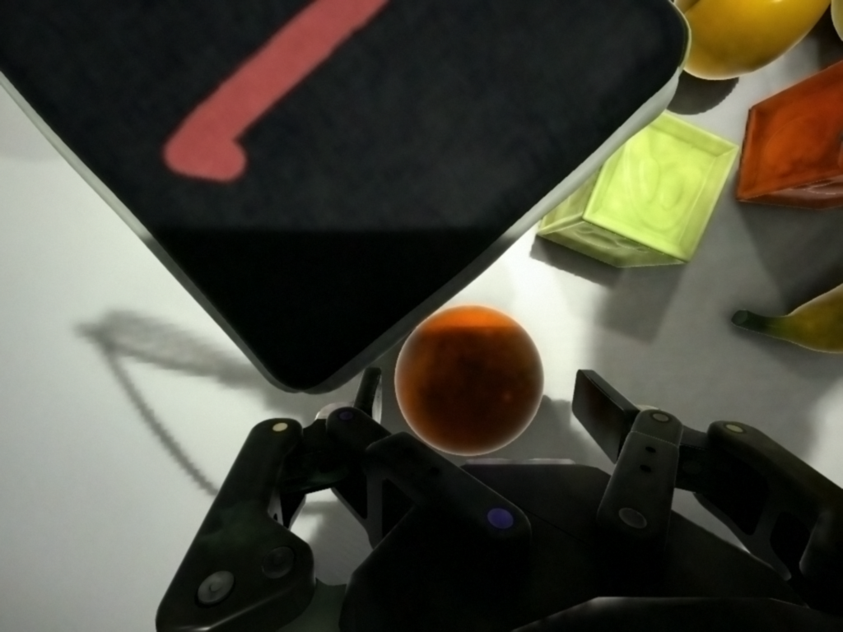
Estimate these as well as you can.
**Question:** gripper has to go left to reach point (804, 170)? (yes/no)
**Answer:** No

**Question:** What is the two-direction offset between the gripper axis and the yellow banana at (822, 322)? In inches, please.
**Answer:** 7.5 right and 0.7 up

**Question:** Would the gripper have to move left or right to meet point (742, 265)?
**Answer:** right

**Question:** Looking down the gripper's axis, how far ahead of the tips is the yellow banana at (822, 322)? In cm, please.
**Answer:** 2.2

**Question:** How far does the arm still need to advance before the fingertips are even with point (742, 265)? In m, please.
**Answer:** 0.053

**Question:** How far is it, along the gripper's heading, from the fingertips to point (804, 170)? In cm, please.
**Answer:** 2.8

